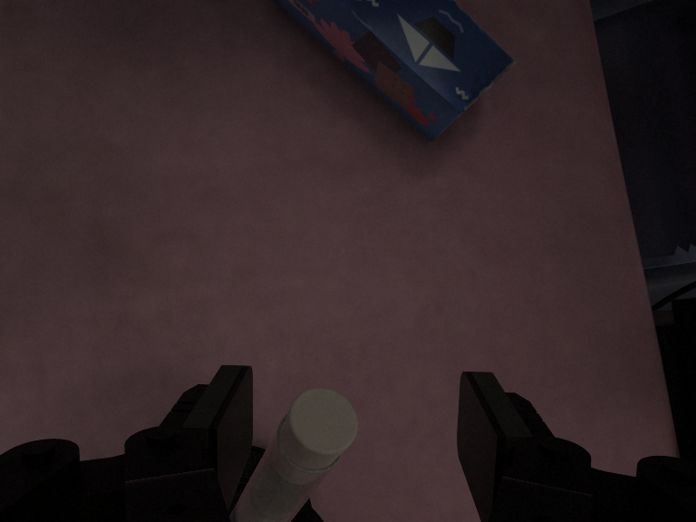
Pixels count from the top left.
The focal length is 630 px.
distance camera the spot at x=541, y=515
80 mm
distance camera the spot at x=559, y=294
379 mm
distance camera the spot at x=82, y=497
100 mm
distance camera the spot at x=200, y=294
344 mm
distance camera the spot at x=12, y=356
325 mm
